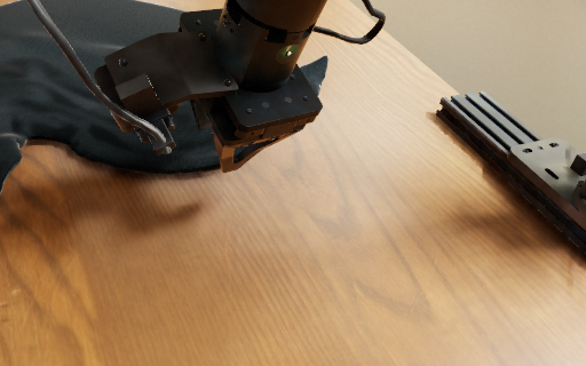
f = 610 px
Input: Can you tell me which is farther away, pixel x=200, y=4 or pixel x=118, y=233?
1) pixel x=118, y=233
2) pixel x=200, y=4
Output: 2)
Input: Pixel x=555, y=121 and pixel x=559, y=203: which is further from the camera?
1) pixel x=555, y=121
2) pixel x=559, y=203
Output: 1)
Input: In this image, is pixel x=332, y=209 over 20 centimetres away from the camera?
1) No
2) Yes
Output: 2)
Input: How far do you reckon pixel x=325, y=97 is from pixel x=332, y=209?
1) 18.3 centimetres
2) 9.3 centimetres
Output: 1)
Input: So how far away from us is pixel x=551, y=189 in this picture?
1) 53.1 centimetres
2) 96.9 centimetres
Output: 1)
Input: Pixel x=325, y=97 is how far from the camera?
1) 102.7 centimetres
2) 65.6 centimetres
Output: 2)
